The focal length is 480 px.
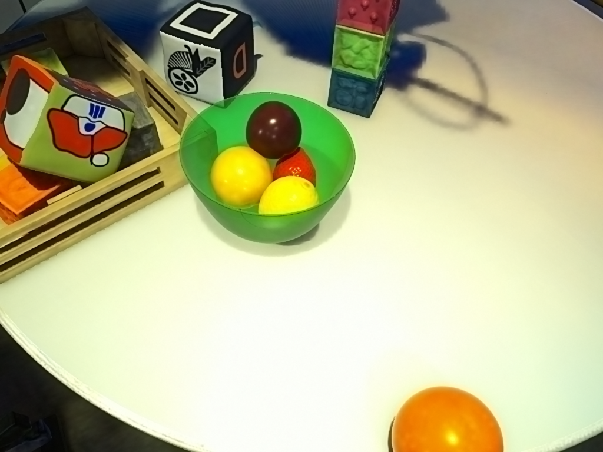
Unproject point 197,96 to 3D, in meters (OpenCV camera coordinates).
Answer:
(-0.124, -0.154, 0.573)

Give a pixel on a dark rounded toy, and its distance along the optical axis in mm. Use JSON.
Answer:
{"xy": [274, 131], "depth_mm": 434}

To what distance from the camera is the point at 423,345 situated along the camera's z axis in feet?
1.33

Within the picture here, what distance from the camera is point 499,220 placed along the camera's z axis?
0.49m

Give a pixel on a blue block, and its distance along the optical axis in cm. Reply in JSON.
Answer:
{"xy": [361, 102], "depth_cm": 56.5}

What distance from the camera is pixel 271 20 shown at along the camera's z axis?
69.4cm

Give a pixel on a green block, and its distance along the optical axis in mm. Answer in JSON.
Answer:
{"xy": [357, 46], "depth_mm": 514}

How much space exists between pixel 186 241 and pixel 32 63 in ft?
0.63

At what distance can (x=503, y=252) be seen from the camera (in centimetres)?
46.9

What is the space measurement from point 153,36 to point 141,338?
1.444 ft

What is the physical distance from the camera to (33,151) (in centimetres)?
37.7

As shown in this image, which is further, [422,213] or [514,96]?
[514,96]

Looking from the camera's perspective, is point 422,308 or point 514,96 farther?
point 514,96

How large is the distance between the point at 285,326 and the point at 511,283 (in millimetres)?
215

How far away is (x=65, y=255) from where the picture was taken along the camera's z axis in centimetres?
44.0

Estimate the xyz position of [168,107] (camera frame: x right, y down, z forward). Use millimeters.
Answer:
(-144, -128, 521)

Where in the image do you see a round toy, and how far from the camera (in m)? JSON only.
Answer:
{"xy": [233, 173], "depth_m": 0.435}

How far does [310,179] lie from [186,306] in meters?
0.16

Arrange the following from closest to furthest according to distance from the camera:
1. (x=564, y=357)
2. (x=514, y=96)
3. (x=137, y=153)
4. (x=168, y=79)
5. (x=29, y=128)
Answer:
1. (x=29, y=128)
2. (x=564, y=357)
3. (x=137, y=153)
4. (x=168, y=79)
5. (x=514, y=96)

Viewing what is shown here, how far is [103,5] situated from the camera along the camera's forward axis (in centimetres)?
69.3

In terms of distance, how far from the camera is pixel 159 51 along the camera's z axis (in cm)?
63.4
